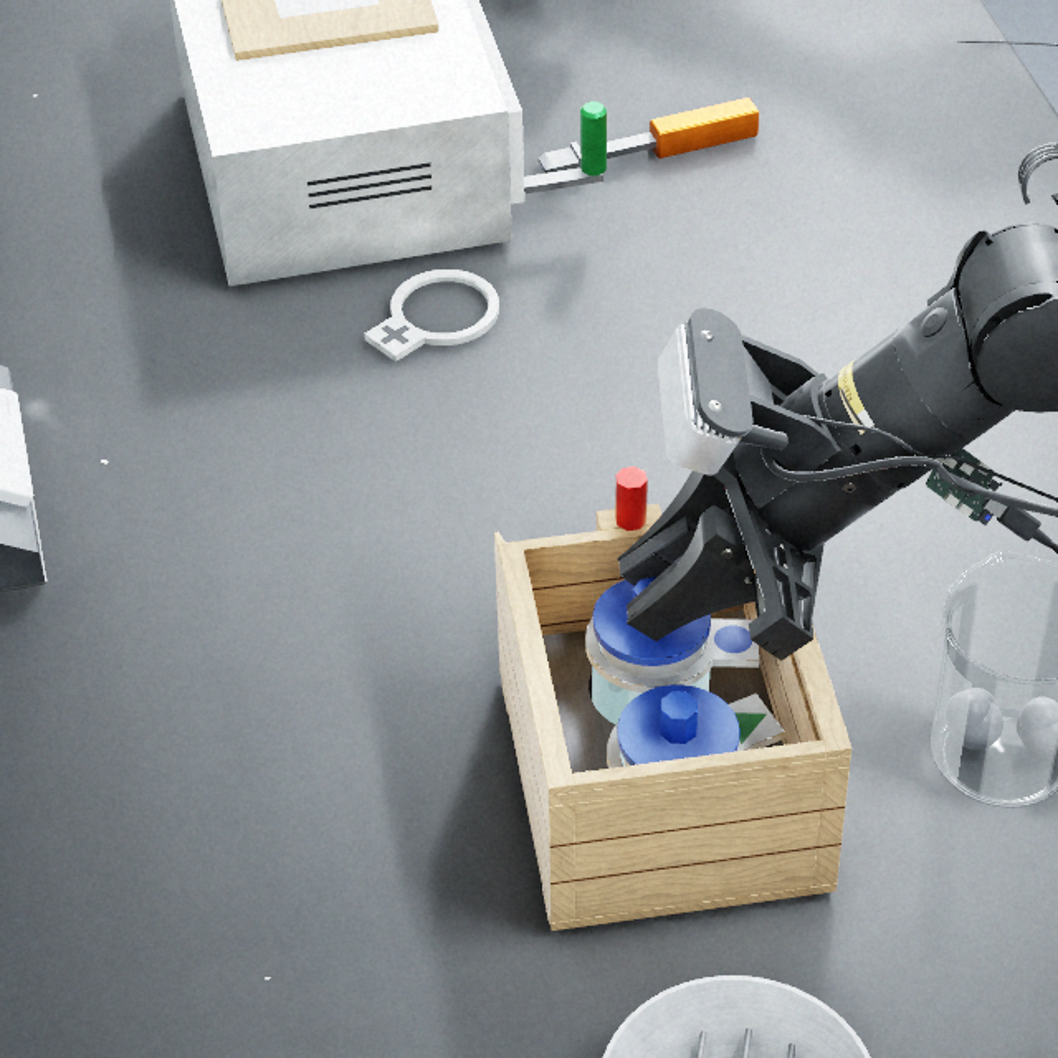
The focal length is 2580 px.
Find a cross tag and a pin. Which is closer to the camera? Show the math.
Cross tag: at (387, 333), depth ≈ 143.8 cm
Pin: at (632, 503), depth ≈ 119.0 cm
Compare the depths: 119.0 < 143.8
Closer to the camera: pin
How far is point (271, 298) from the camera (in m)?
1.470
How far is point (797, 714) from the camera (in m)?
1.145
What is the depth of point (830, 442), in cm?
108.1
